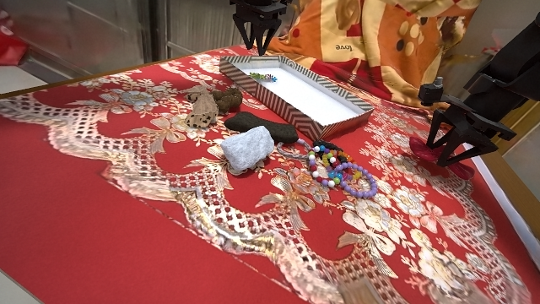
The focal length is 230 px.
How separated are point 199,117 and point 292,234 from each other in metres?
0.238

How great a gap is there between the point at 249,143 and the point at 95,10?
1796 millimetres

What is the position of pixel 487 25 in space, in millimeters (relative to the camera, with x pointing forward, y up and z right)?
(778, 436, 752)

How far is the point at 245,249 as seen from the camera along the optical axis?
23.1 cm

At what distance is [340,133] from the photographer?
48.4cm

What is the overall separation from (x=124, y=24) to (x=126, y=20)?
0.030m

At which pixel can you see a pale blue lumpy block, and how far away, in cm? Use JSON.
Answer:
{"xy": [245, 152], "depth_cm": 29.6}

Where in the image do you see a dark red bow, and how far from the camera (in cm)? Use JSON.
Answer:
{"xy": [425, 153], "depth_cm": 41.2}

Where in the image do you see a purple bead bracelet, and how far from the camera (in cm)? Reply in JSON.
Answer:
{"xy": [374, 192], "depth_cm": 34.1}

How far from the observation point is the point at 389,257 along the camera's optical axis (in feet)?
0.878

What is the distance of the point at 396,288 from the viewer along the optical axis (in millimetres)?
240

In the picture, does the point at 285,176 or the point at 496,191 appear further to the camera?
the point at 496,191

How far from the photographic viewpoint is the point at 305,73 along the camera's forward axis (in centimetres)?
67.1

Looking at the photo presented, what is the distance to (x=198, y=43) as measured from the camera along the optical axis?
4.112 ft

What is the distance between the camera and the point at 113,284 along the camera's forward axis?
0.595 feet

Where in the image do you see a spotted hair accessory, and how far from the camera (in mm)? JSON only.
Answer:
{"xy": [202, 111], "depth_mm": 364}

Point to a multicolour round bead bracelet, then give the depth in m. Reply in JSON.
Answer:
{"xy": [313, 163], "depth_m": 0.346}

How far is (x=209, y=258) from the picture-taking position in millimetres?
215

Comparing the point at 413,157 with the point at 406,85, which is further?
the point at 406,85

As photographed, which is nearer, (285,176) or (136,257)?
(136,257)

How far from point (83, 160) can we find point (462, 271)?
48.1 centimetres

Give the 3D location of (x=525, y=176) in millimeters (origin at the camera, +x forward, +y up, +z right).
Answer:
(914, -101, 1036)

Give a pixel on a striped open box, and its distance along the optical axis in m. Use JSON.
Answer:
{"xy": [339, 109], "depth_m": 0.584}
